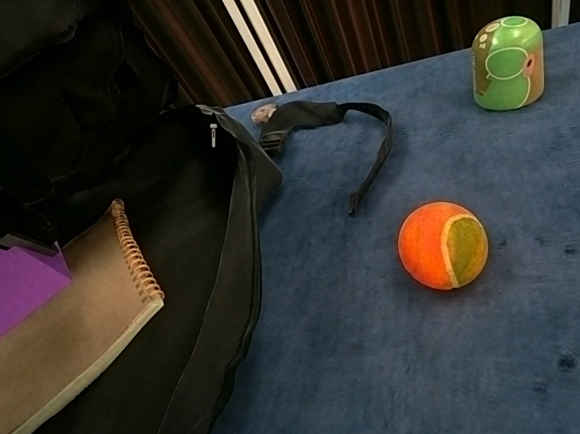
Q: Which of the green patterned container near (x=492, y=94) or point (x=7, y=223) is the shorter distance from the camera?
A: point (x=7, y=223)
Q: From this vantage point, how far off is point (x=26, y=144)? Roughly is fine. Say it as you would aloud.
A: ten inches
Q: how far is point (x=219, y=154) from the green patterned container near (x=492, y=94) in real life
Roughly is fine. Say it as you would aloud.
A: twelve inches
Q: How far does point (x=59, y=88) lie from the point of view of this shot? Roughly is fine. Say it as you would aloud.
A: ten inches
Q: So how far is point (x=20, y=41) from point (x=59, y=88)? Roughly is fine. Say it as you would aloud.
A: two inches
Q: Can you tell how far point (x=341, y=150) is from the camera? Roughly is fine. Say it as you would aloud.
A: thirteen inches
